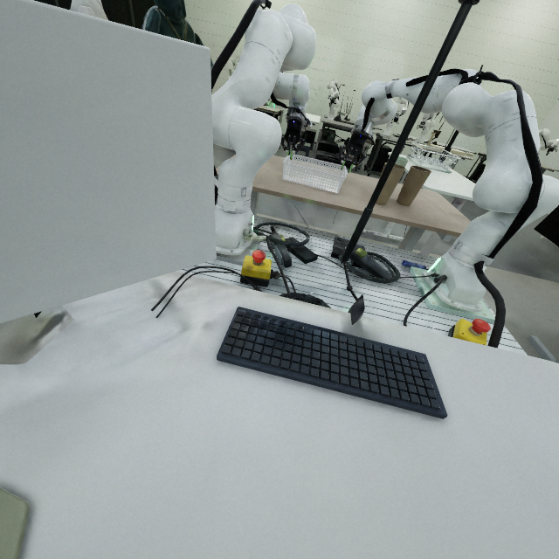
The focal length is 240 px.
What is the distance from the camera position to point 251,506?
0.311m

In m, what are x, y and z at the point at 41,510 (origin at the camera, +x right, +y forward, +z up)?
(-0.278, 0.278, -0.269)

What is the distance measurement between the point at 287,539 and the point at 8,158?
0.525 m

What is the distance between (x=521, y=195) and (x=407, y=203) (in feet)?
1.667

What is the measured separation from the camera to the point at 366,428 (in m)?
0.409

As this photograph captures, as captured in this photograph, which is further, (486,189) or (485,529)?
(486,189)

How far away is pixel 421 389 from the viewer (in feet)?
1.500

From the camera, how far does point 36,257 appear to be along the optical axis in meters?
0.292

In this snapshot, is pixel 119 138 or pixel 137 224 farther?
pixel 137 224

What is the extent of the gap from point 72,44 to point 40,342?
438 millimetres

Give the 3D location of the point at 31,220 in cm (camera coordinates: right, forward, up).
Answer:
(-28.3, 27.2, 6.7)

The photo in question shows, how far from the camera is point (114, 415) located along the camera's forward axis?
0.361m

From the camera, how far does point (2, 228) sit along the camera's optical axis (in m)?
0.260

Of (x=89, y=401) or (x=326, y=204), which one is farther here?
(x=326, y=204)

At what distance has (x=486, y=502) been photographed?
1.172 feet

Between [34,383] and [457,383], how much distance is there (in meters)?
0.782

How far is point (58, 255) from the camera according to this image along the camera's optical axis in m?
0.306
